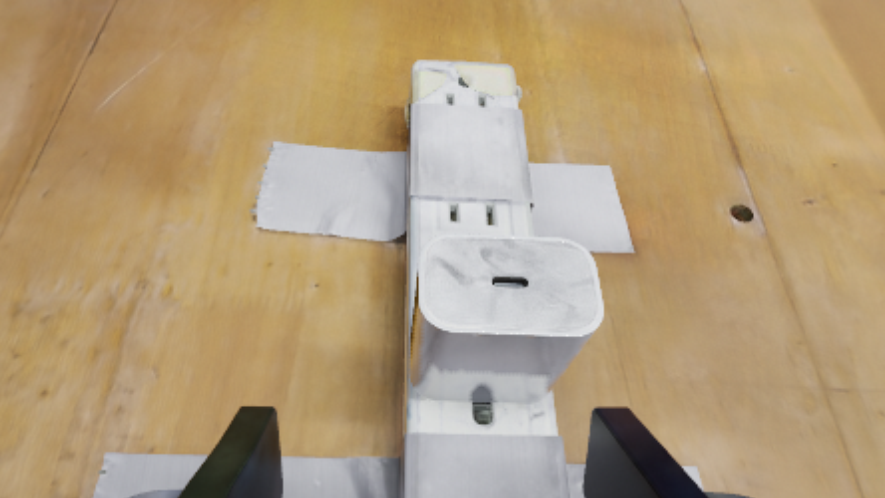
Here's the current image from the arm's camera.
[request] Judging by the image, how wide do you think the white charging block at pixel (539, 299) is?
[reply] Something like 41 mm.
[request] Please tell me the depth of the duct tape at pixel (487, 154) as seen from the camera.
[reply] Looks like 200 mm.
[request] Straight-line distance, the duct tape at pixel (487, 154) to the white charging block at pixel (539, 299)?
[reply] roughly 97 mm
